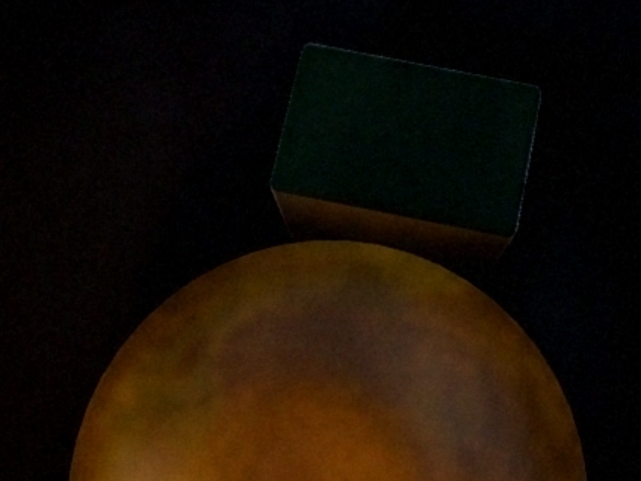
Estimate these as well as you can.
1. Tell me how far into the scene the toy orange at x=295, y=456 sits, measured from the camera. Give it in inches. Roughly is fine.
Approx. 4 inches.
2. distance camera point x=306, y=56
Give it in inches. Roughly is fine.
Approx. 6 inches.
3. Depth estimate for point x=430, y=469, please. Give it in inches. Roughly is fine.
Approx. 4 inches.
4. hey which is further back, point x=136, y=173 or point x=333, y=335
Point x=136, y=173.
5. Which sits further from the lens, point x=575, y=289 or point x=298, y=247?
Point x=575, y=289.
